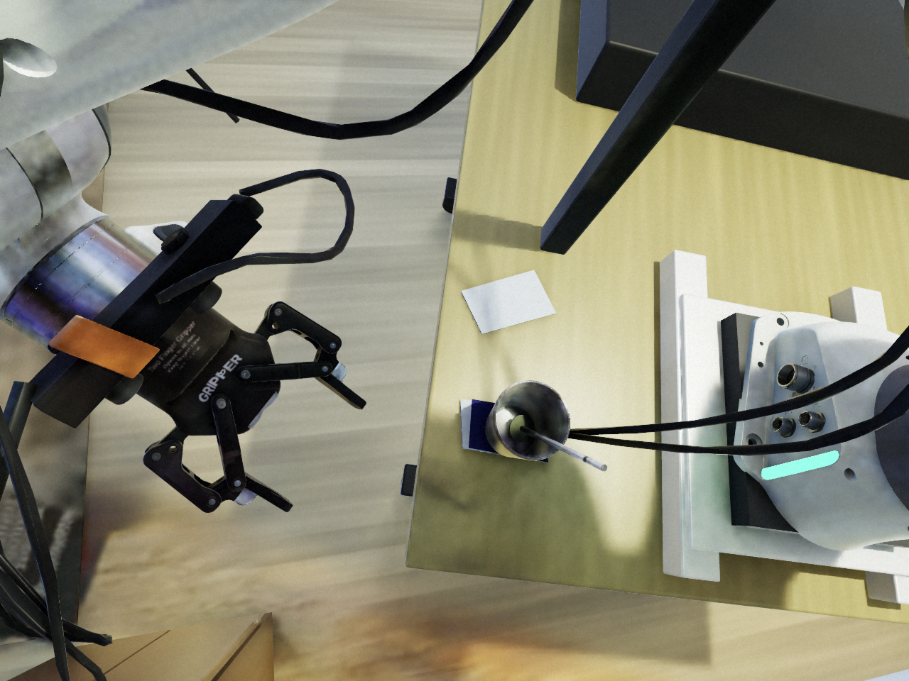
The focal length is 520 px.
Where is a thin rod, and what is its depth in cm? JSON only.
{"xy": [520, 428], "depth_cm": 49.3}
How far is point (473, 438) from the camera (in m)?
0.494
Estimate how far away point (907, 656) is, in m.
1.379
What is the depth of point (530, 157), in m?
0.612
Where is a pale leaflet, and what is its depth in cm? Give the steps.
Location: (507, 304)
Edges: (501, 279), (514, 324)
Size in the image = √((514 − 501)² + (324 − 279)²) = 47 px
True size ≈ 5.2 cm
Distance from the camera = focal length × true size / size in the image = 520 × 5.2 / 47 = 57.5 cm
